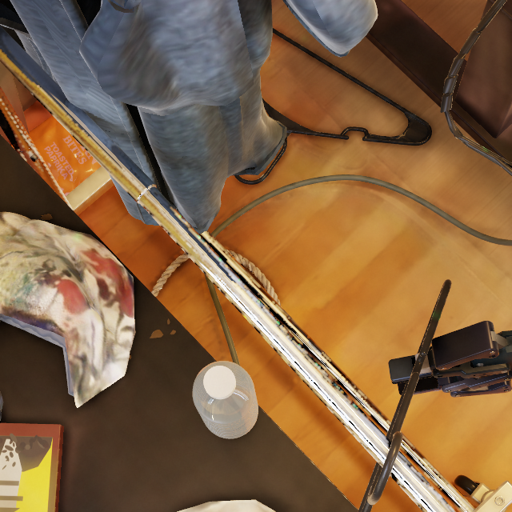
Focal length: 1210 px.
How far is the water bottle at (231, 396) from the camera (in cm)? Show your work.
Actual span ≈ 5.9 cm
Endpoints: (199, 413), (254, 385)
Span in the image = sqrt((254 - 199)^2 + (413 - 385)^2) = 62 px
Depth = focal length * actual span / span in the image = 1210 * 5.9 / 62 = 115.1 cm
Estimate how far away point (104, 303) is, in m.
1.313
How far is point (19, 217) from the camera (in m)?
1.352
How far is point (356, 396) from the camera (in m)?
1.660
